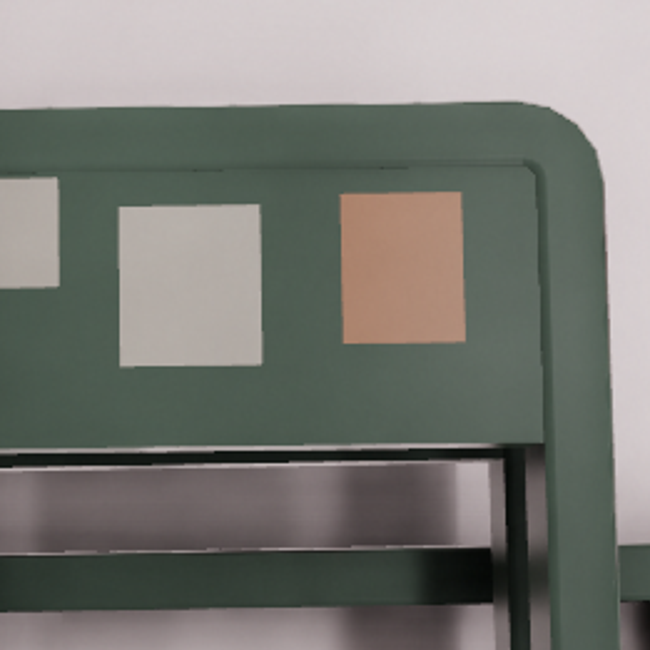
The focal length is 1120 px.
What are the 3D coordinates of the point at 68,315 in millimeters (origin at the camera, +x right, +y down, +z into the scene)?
(-25, -1, 110)

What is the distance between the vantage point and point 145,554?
0.431ft

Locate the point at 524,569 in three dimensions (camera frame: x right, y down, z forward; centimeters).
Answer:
(2.3, 2.8, 12.8)

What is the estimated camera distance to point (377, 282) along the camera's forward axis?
0.113 meters

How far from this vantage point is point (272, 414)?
0.360ft

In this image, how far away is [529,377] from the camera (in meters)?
0.113

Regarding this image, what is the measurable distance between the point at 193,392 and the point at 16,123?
3.2cm

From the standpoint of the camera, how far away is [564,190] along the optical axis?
11.7 centimetres

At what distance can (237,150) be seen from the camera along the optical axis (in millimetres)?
114

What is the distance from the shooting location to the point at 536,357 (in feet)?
0.373

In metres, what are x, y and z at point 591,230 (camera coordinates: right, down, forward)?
(0.026, -0.009, 0.116)

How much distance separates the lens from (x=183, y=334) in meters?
0.110

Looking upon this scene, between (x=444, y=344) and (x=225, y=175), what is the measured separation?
2.8 centimetres

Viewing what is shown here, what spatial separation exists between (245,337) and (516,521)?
41 mm

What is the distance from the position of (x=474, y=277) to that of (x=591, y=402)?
0.055 ft

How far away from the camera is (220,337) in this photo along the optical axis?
0.110 m

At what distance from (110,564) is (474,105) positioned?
0.065 meters
